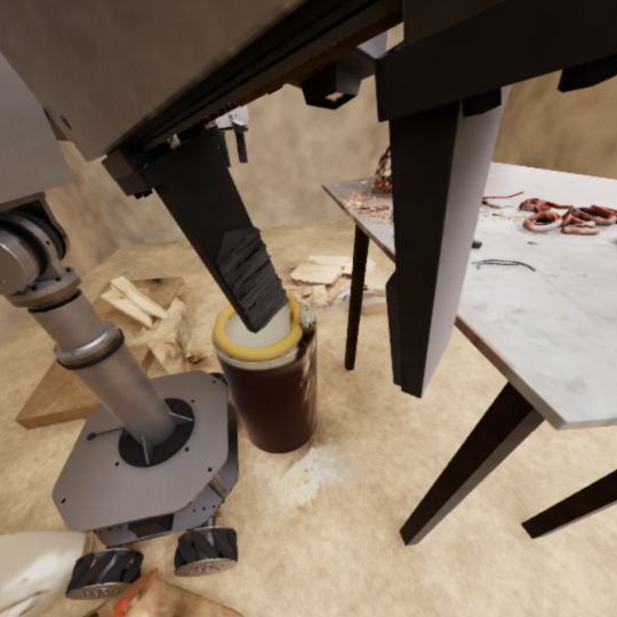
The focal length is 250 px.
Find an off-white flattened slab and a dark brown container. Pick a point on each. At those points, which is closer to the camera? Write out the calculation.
Off-white flattened slab: at (12, 584), depth ≈ 74.7 cm
Dark brown container: at (284, 403), depth ≈ 84.6 cm
Comparison: 74.7 < 84.6
Answer: off-white flattened slab
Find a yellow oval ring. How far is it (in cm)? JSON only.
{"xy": [247, 352], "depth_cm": 69.6}
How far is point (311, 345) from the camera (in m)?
0.785
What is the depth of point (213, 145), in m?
0.095
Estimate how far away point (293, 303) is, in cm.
84.8
